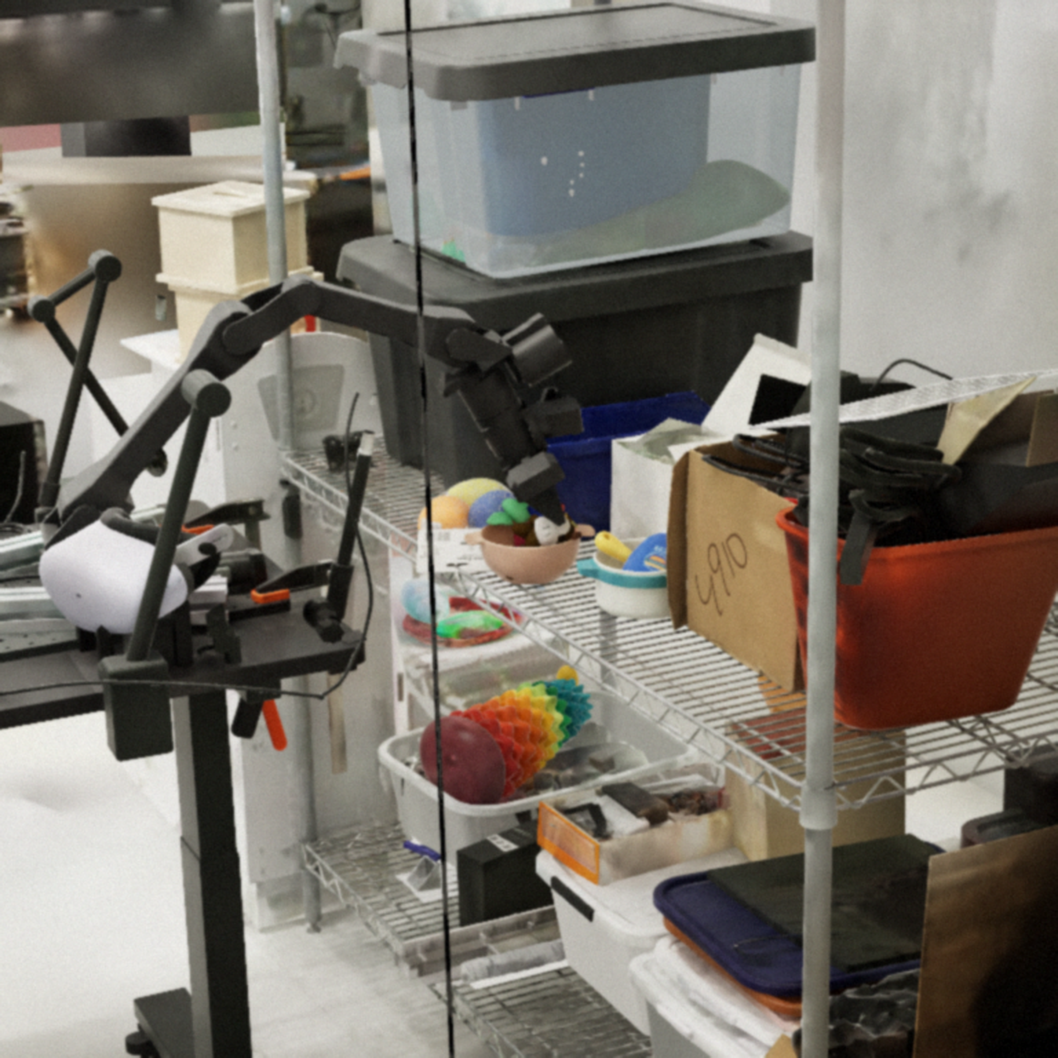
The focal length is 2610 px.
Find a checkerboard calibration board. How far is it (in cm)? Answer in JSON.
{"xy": [981, 387], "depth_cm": 264.2}
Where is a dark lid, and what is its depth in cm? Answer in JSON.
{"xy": [559, 51], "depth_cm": 318.1}
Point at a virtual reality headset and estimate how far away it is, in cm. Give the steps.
Location: (106, 558)
Endpoints: (78, 626), (109, 508)
Span in pixels = √((109 − 78)² + (626 − 508)²) = 122 px
Real span ≈ 13.6 cm
Depth = focal length × real span / span in pixels = 2610 × 13.6 / 122 = 291.0 cm
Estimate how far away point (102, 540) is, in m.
2.710
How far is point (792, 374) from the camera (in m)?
3.121
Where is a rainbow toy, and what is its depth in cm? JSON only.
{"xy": [559, 708], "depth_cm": 373.3}
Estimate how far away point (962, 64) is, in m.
3.864
